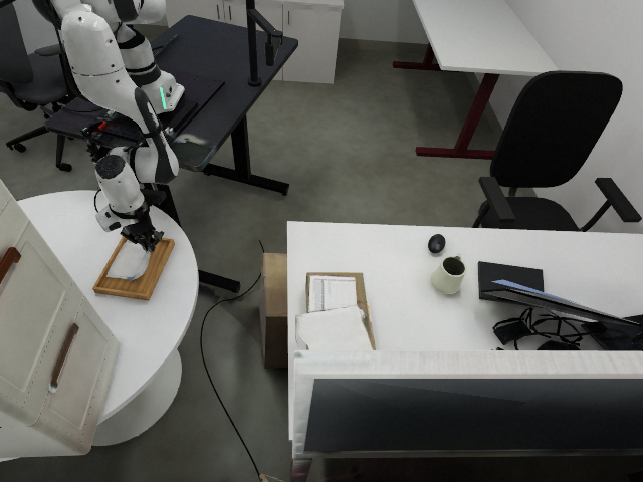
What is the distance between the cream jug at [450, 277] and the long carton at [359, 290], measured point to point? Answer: 1.0 feet.
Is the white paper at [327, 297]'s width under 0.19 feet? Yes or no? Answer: No.
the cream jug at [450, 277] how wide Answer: 0.4 feet.
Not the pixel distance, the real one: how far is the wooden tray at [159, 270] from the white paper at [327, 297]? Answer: 1.8 feet.
